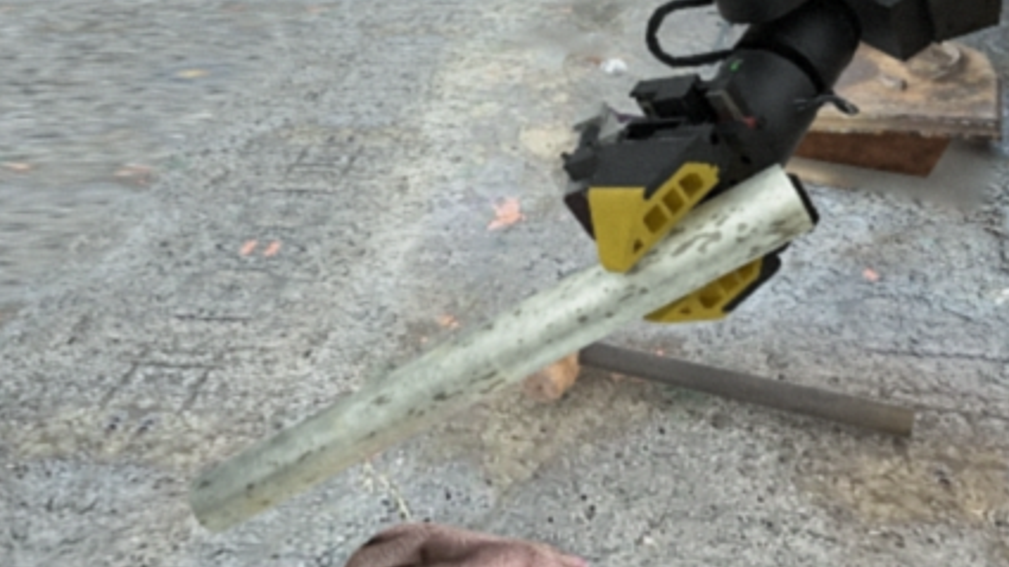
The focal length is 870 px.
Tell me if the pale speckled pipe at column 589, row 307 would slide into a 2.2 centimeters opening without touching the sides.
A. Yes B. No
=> B. No
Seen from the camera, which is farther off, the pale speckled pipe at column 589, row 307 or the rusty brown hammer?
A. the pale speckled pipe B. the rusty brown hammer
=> B. the rusty brown hammer
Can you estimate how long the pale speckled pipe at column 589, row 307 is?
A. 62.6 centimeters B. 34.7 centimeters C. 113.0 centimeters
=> B. 34.7 centimeters
